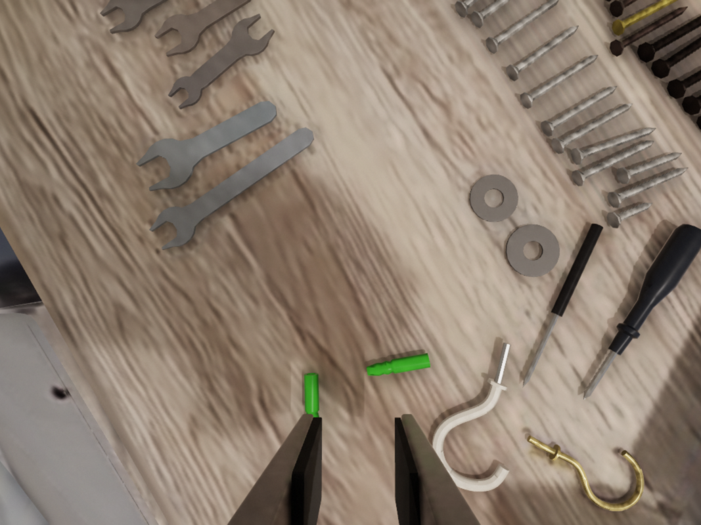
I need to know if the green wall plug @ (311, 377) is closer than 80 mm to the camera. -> No
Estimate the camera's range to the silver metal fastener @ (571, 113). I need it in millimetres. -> The silver metal fastener @ (571, 113) sits about 205 mm away.
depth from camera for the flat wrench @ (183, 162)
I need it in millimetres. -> It's 219 mm away.
